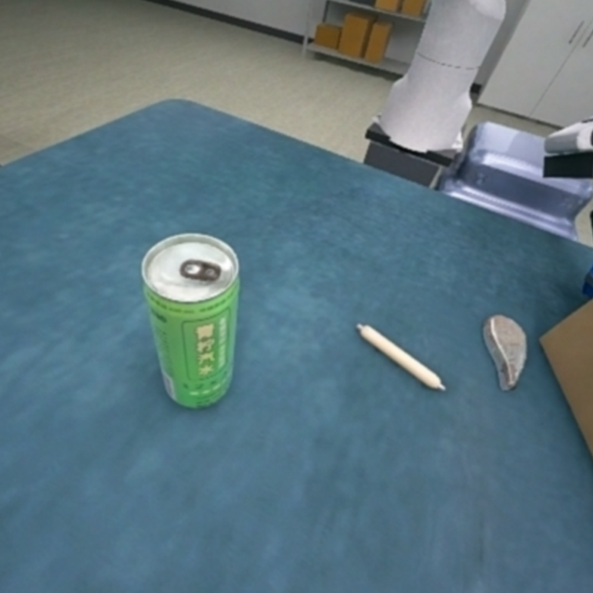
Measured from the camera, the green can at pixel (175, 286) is 19.1 cm away.
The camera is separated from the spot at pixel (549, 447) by 33.0 cm.
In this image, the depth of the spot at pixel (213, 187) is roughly 49.5 cm.
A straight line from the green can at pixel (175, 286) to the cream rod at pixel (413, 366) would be 24.6 cm long.
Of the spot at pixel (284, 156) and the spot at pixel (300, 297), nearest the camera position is the spot at pixel (300, 297).
